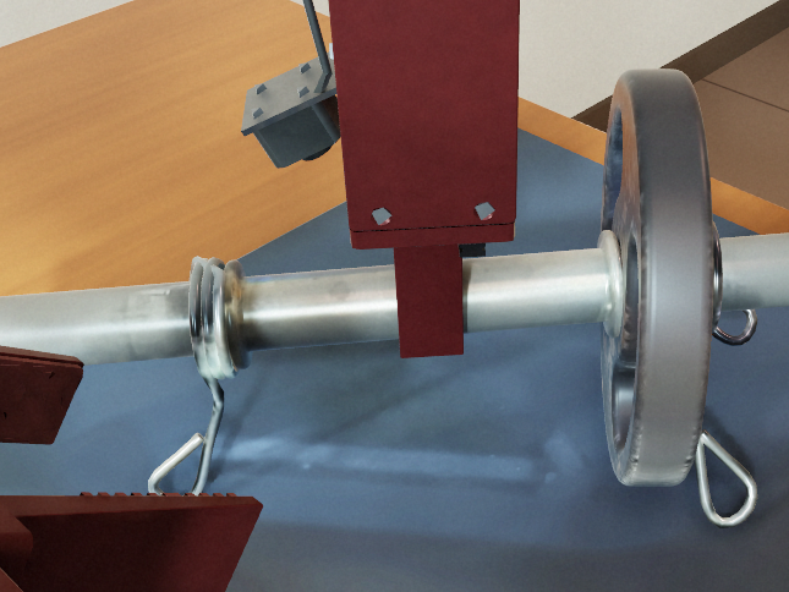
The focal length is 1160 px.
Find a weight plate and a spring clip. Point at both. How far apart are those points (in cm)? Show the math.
Weight plate: pixel (651, 395), depth ≈ 36.1 cm
Spring clip: pixel (213, 351), depth ≈ 39.6 cm
Offset in the image plane ≈ 14.5 cm
Depth offset = 39.6 - 36.1 = 3.5 cm
Total distance = √(offset in the image plane² + depth offset²) = √(14.5² + 3.5²) = 14.9 cm
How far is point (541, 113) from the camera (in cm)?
68.0
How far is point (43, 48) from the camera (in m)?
0.75
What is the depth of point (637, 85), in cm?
38.4
